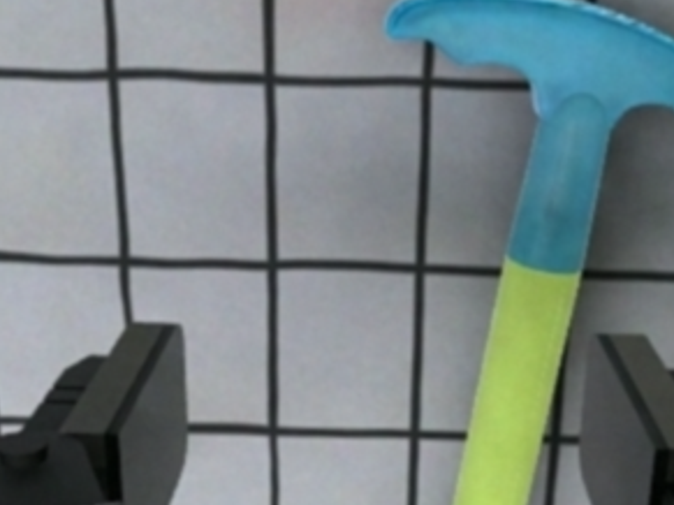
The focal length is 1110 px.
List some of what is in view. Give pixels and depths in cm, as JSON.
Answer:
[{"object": "blue toy", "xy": [547, 246], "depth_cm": 24.6}]

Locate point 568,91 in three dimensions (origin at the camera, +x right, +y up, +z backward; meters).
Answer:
(0.050, 0.035, -0.240)

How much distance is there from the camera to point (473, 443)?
0.871ft

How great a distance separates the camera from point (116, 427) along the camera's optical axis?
0.394ft

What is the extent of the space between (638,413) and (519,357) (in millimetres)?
130

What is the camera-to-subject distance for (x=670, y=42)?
0.233 metres

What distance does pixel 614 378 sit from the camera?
5.35 inches

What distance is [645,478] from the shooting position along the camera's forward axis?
0.394 ft

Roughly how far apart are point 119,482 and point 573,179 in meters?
0.149

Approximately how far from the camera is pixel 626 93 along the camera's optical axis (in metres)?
0.240

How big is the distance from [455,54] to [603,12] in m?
0.032

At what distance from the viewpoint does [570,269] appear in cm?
24.9

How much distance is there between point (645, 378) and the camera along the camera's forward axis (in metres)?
0.134

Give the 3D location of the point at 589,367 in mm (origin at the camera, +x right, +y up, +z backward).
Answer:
(35, -16, -152)
